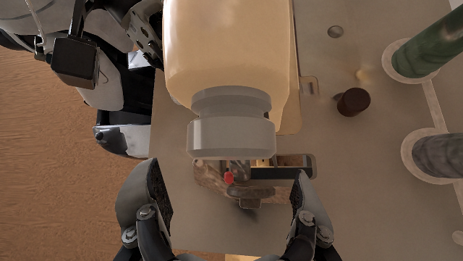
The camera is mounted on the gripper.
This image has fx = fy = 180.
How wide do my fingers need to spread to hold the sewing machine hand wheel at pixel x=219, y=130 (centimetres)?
~6.2 centimetres.
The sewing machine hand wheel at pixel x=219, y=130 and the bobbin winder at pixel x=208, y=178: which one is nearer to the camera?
The sewing machine hand wheel.
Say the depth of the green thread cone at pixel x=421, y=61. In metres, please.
~0.233 metres.
